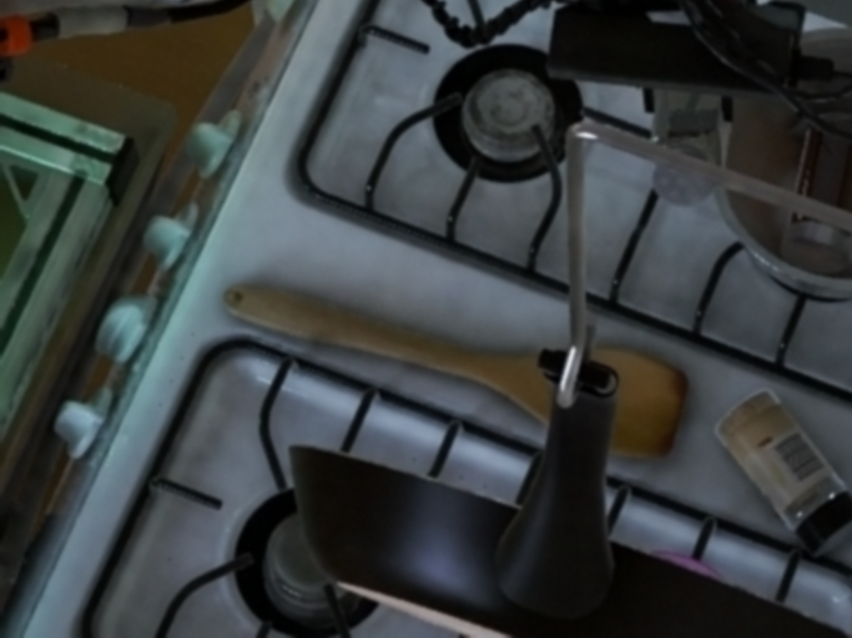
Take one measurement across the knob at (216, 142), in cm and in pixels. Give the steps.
Actual size ≈ 3.1 cm
Edge pixels: (192, 130), (231, 150)
Size in the image = √((231 − 192)² + (150 − 130)²) = 44 px
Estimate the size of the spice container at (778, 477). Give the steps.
Actual size ≈ 8.3 cm
Edge pixels: (736, 405), (817, 509)
Size in the image = √((817 − 736)² + (509 − 405)²) = 132 px
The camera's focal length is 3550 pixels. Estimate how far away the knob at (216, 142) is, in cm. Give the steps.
Depth = focal length × actual size / size in the image = 3550 × 3.1 / 44 = 250.1 cm
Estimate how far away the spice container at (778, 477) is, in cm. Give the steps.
Depth = focal length × actual size / size in the image = 3550 × 8.3 / 132 = 223.2 cm
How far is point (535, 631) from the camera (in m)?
1.358
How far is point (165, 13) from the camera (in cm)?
172.3
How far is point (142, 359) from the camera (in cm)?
232.4
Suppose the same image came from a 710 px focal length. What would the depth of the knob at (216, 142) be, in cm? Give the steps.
Depth = focal length × actual size / size in the image = 710 × 3.1 / 44 = 50.0 cm
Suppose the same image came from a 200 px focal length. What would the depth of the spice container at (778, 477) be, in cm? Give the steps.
Depth = focal length × actual size / size in the image = 200 × 8.3 / 132 = 12.6 cm
